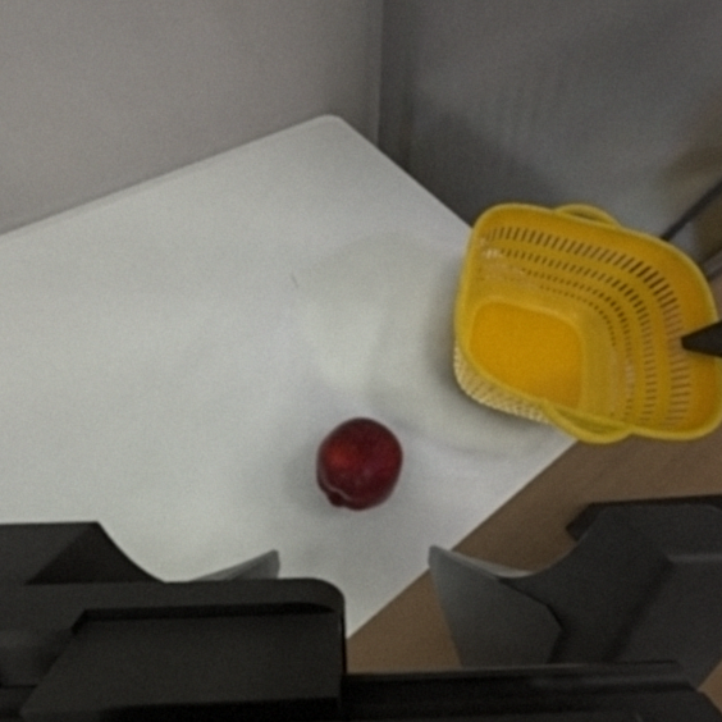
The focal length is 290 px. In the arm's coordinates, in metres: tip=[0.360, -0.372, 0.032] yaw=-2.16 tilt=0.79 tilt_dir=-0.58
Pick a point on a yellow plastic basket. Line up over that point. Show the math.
Yellow plastic basket: at (549, 380)
Going straight down, the gripper lands at: (354, 539)
Offset right in the image ≈ 0.198 m
Offset up in the image ≈ 0.141 m
Image right, in the arm's axes = (cos(yaw), sin(yaw)) = (cos(-2.16), sin(-2.16)) = (-0.556, -0.831)
Image up, in the arm's axes = (-sin(yaw), cos(yaw)) = (0.831, -0.556)
Move = offset right * image right + offset up * image up = 0.198 * (-0.556, -0.831) + 0.141 * (0.831, -0.556) = (0.007, -0.243) m
Goal = tip + move = (0.360, -0.372) + (0.007, -0.243) = (0.367, -0.615) m
Length of the move = sqrt(0.007^2 + (-0.243)^2) = 0.243 m
Lined up already (within 0.02 m)? 0.243 >= 0.02, so no
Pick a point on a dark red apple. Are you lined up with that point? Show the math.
Dark red apple: at (360, 460)
Going straight down, the gripper lands at: (354, 539)
Offset right in the image ≈ 0.006 m
Offset up in the image ≈ 0.054 m
Image right, in the arm's axes = (cos(yaw), sin(yaw)) = (cos(-2.16), sin(-2.16)) = (-0.556, -0.831)
Image up, in the arm's axes = (-sin(yaw), cos(yaw)) = (0.831, -0.556)
Move = offset right * image right + offset up * image up = 0.006 * (-0.556, -0.831) + 0.054 * (0.831, -0.556) = (0.042, -0.035) m
Goal = tip + move = (0.360, -0.372) + (0.042, -0.035) = (0.402, -0.407) m
Length of the move = sqrt(0.042^2 + (-0.035)^2) = 0.055 m
Lined up (within 0.02 m)? 0.055 >= 0.02, so no
